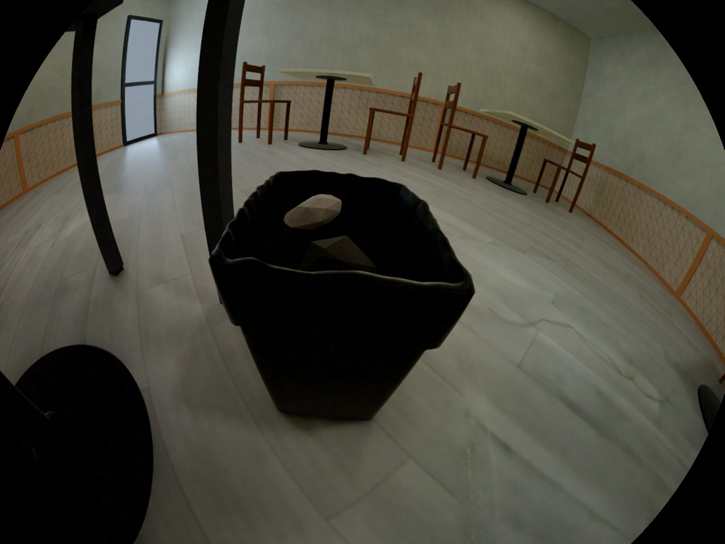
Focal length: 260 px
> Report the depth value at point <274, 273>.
17.8cm
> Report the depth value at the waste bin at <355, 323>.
21.1cm
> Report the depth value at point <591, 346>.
60.1cm
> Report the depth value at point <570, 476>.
28.9cm
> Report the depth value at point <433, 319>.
20.2cm
